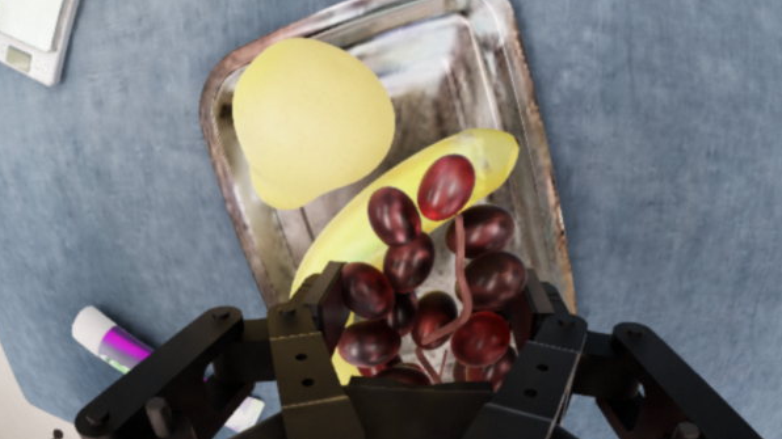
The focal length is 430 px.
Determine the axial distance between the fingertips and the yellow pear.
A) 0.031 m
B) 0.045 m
A
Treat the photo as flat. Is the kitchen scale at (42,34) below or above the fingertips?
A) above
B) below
A
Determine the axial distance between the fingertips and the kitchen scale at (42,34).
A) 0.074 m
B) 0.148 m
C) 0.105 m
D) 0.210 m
A
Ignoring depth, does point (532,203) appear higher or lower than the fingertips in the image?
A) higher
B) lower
A
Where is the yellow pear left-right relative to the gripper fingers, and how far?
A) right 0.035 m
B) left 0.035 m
B
